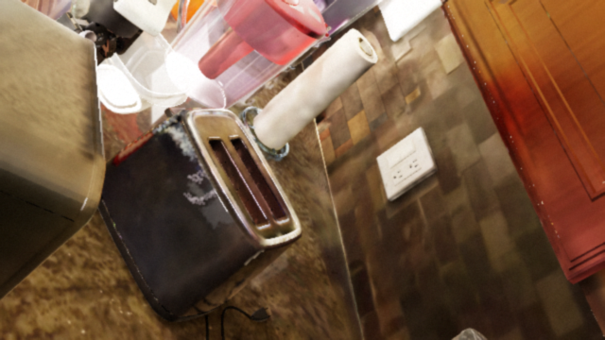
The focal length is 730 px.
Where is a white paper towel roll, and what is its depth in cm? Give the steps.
Pixel: (273, 130)
Edge pixels: (259, 139), (368, 41)
Size in pixels = sqrt((368 - 259)**2 + (139 - 41)**2) = 147 px
Physical size ~ 29.0 cm
Distance from the camera = focal length * physical size / size in pixels = 730 * 29.0 / 147 = 144.0 cm
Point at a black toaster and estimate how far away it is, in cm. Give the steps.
Pixel: (180, 189)
Edge pixels: (146, 131), (241, 288)
Size in pixels = sqrt((241 - 146)**2 + (288 - 131)**2) = 184 px
Physical size ~ 24.9 cm
Distance from the camera = focal length * physical size / size in pixels = 730 * 24.9 / 184 = 98.8 cm
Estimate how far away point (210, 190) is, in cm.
92.5
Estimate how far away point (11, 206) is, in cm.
45.4
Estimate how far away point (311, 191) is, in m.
1.515
